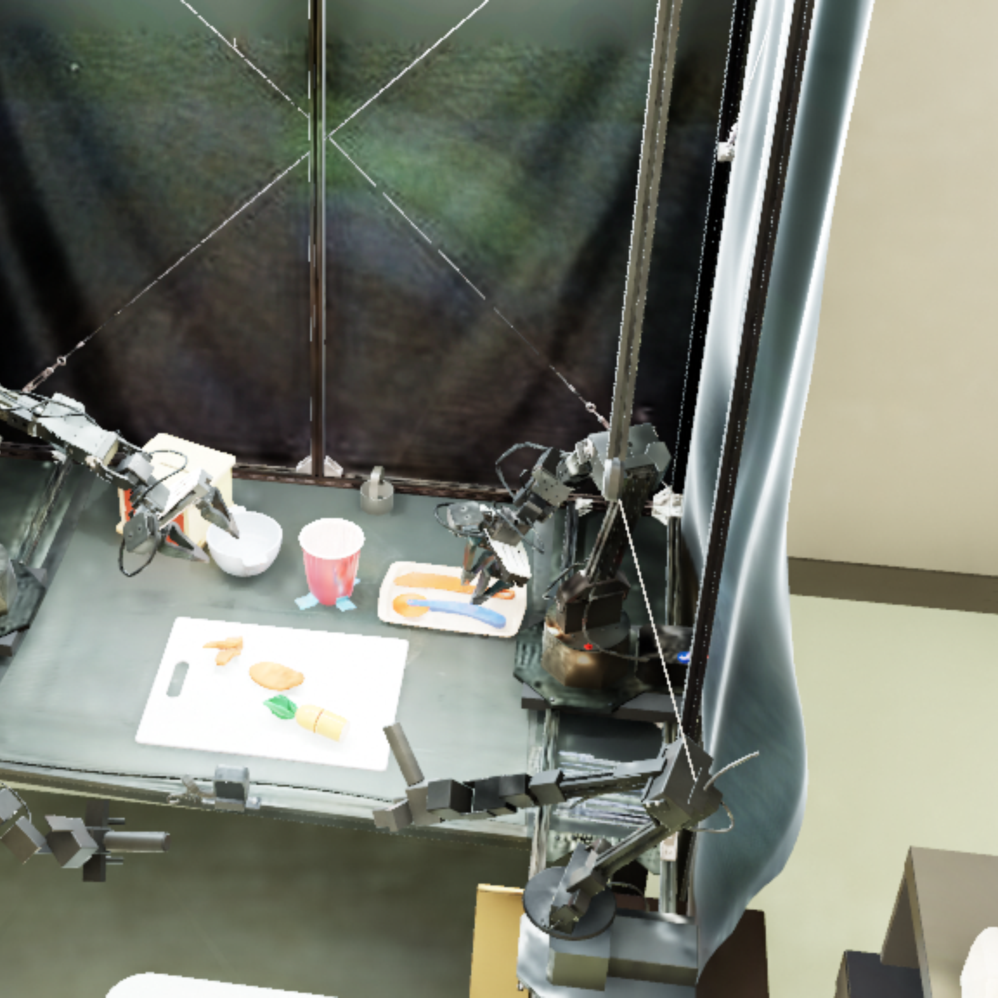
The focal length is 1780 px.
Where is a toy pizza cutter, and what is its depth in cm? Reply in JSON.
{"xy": [409, 605], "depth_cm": 278.4}
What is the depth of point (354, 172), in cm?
271.5
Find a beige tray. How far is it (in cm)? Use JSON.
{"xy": [501, 607], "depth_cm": 279.4}
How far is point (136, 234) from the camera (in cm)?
283.8
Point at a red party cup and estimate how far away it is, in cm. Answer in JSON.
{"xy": [331, 576], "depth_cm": 275.2}
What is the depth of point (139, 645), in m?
2.726
